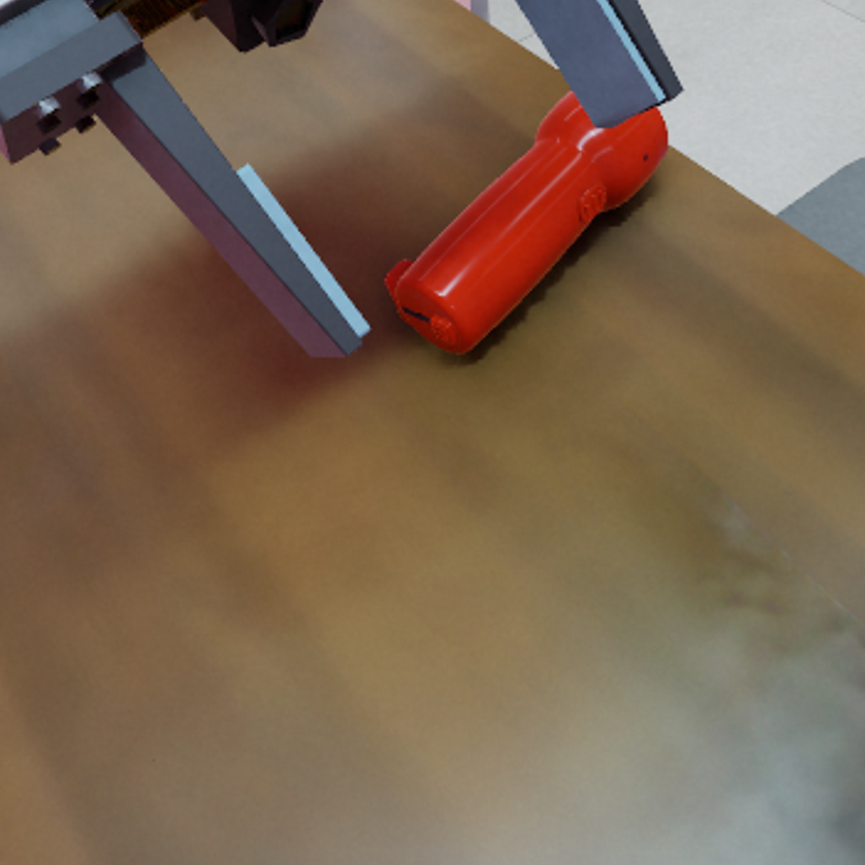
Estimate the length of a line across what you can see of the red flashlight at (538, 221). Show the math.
True span ≈ 3.5 cm
Edges: (496, 180), (566, 249)
Span in pixels = √((566 − 496)² + (249 − 180)²) = 98 px
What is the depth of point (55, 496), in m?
0.31
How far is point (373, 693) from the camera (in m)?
0.27
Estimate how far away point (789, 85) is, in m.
1.60
